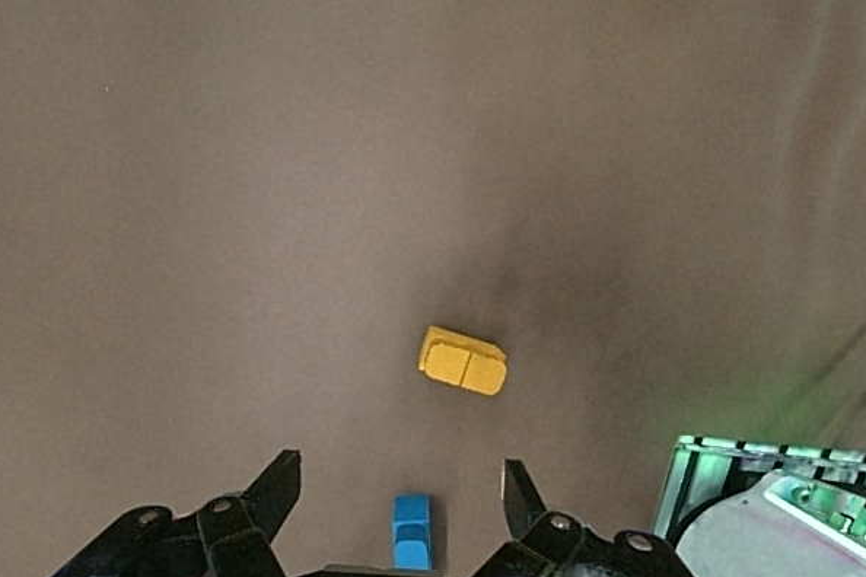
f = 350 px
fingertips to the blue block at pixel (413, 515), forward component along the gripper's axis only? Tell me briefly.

Looks like 13.5 centimetres.

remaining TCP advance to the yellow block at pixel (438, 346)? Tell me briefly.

Something like 10.1 centimetres.

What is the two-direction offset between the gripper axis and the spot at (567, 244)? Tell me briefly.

Shift 12.6 centimetres right and 11.6 centimetres up.

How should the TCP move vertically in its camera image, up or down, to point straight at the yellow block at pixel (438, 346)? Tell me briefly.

That's a move up.

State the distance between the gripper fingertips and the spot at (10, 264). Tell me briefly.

It measures 39.9 centimetres.

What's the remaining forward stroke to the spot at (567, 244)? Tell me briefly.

Still 15.9 centimetres.

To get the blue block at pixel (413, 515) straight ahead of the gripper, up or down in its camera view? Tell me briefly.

Move the hand down.

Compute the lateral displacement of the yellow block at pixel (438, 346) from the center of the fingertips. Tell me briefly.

Best guess: 1.7 centimetres right.

